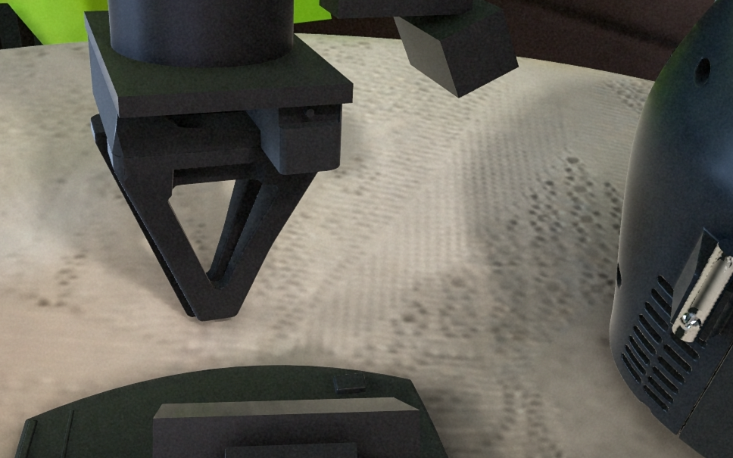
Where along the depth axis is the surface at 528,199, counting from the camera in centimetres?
It's roughly 39.8 centimeters from the lens.
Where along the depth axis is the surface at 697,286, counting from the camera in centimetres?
It's roughly 25.0 centimeters from the lens.
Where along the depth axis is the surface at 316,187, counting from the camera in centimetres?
It's roughly 39.1 centimeters from the lens.
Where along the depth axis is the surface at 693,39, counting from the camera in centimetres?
It's roughly 28.6 centimeters from the lens.
